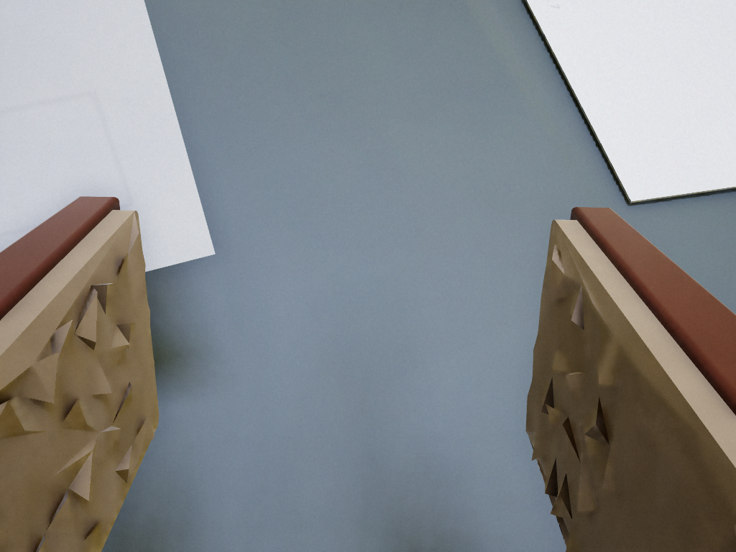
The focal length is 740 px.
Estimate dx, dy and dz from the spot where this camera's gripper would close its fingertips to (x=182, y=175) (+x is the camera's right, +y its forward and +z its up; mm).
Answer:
(-21, 22, 17)

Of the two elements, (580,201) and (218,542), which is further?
(580,201)

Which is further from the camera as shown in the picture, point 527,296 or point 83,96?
point 527,296

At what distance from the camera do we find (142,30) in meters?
0.082

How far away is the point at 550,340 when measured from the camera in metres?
0.064

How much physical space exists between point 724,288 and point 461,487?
2.79 inches

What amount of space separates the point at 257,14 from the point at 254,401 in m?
0.094

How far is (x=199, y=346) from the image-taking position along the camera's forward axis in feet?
0.415

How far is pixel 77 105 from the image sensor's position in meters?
0.084

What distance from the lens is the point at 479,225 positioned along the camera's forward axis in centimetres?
14.8

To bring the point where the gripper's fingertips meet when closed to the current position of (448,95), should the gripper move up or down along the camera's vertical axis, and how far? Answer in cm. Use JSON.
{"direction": "up", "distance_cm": 4.5}

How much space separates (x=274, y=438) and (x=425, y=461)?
2.5cm

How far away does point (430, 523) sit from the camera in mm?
117

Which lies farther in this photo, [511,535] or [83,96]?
[511,535]

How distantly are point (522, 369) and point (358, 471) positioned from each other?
3.5cm

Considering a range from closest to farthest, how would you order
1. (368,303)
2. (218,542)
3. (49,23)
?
(49,23), (218,542), (368,303)

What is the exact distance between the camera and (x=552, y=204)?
154mm

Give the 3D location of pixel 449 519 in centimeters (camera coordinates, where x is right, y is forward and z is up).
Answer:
(1.3, 11.8, -3.8)

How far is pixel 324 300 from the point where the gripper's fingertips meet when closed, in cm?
6.5

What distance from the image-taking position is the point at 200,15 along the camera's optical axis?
6.59 inches

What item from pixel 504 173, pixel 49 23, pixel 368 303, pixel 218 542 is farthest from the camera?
pixel 504 173

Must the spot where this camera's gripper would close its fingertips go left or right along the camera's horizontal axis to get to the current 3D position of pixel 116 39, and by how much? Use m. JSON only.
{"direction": "left", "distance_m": 0.025}

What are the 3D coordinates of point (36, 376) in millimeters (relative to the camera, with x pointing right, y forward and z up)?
(-20, 44, -6)

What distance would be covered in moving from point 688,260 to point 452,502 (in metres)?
0.073

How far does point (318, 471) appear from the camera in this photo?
118mm

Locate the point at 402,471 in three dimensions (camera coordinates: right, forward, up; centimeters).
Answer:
(0.6, 12.0, -3.2)
